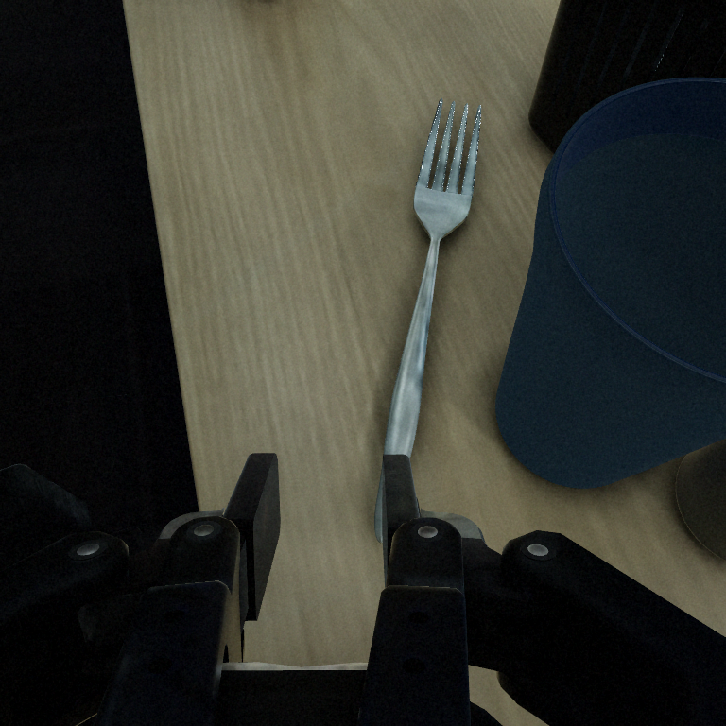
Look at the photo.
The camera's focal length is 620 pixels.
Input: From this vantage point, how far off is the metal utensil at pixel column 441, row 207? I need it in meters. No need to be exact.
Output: Around 0.28 m.
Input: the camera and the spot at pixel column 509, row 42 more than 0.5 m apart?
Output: No
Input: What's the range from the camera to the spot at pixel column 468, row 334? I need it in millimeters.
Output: That's 259 mm.
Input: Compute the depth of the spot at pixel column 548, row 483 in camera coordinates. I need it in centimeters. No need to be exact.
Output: Somewhere near 23 cm.
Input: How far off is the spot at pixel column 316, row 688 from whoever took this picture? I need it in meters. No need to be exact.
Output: Approximately 0.08 m.
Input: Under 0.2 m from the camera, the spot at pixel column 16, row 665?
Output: Yes
